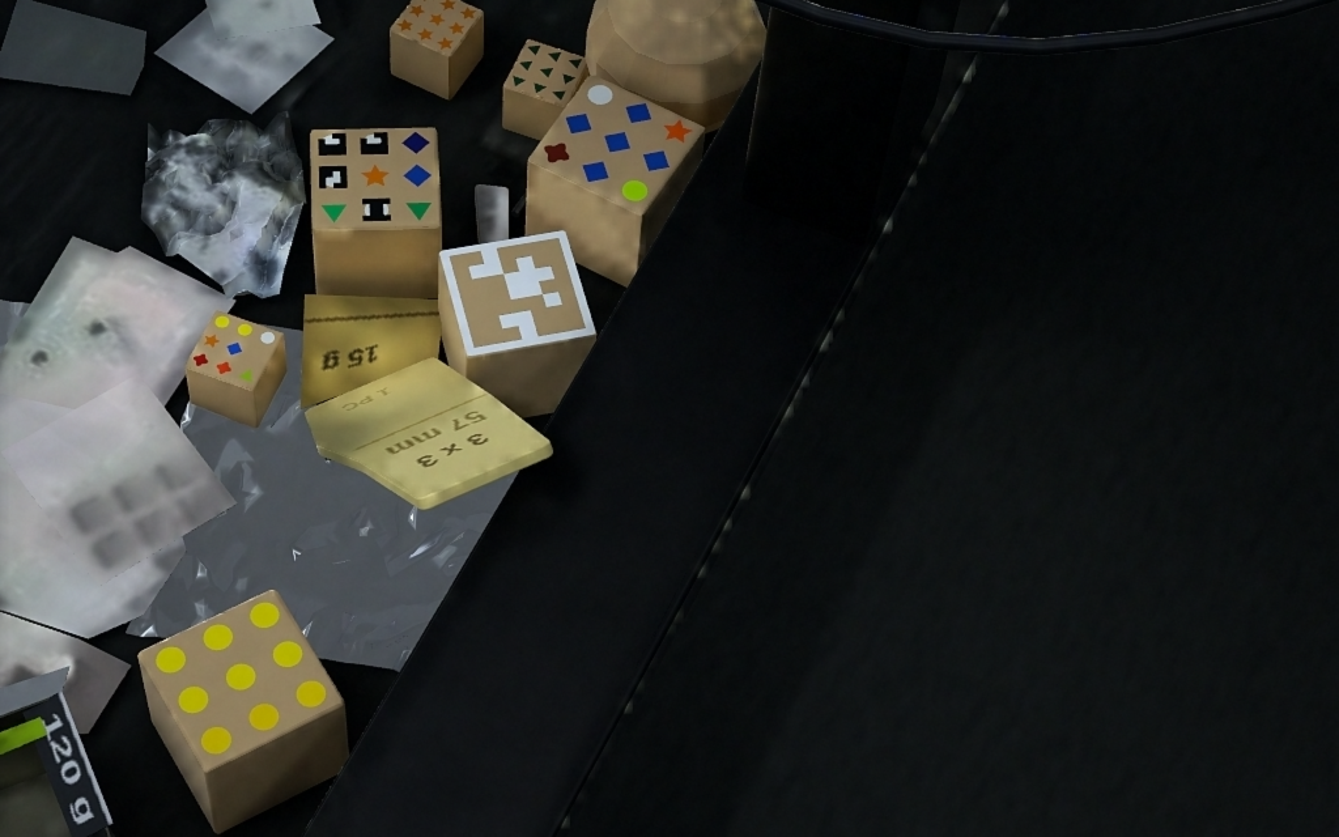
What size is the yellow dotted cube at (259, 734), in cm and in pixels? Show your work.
Actual size ≈ 7.6 cm
Opposite edges: (202, 622), (291, 796)
Size in pixels = sqrt((291 - 202)^2 + (796 - 622)^2) = 195 px
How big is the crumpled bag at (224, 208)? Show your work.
Actual size ≈ 7.1 cm
Opposite edges: (141, 216), (305, 201)
Size in pixels = sqrt((305 - 141)^2 + (216 - 201)^2) = 165 px
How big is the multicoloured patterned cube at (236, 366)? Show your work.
Actual size ≈ 4.1 cm
Opposite edges: (217, 413), (254, 323)
Size in pixels = sqrt((254 - 217)^2 + (413 - 323)^2) = 97 px
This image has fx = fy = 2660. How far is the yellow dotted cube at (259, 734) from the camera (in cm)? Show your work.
Depth = focal length * actual size / size in pixels = 2660 * 7.6 / 195 = 103.7 cm
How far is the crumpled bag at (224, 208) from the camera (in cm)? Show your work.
Depth = focal length * actual size / size in pixels = 2660 * 7.1 / 165 = 114.5 cm
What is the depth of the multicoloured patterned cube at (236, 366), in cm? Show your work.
Depth = focal length * actual size / size in pixels = 2660 * 4.1 / 97 = 112.4 cm
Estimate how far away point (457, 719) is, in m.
0.948
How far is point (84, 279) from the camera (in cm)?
113.1
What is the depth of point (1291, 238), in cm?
119.7
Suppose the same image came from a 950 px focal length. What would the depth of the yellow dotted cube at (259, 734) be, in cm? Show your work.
Depth = focal length * actual size / size in pixels = 950 * 7.6 / 195 = 37.0 cm
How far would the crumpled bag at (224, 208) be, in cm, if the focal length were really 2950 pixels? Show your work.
Depth = focal length * actual size / size in pixels = 2950 * 7.1 / 165 = 126.9 cm
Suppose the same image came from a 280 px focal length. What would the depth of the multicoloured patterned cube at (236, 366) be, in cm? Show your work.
Depth = focal length * actual size / size in pixels = 280 * 4.1 / 97 = 11.8 cm
